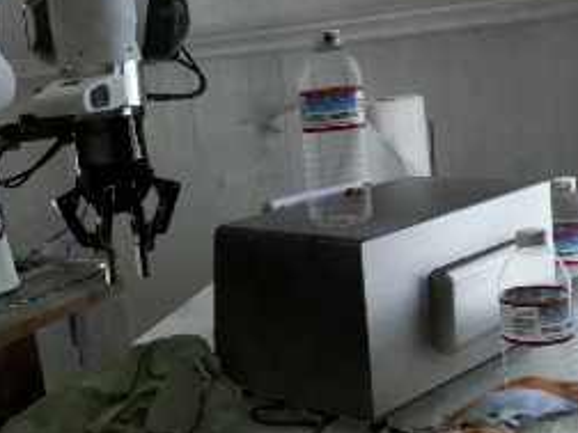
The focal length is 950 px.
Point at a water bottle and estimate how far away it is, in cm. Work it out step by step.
Position in the image: (526, 321)
Endpoints: (502, 345), (573, 341)
Size in pixels = √((573 − 502)² + (345 − 341)²) = 71 px
Actual size ≈ 6.1 cm
Depth = focal length × actual size ÷ size in pixels = 950 × 6.1 ÷ 71 = 81.6 cm
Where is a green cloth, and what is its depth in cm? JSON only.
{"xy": [136, 415], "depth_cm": 97.4}
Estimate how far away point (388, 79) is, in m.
2.384
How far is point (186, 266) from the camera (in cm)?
266.4
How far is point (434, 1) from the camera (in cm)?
231.3
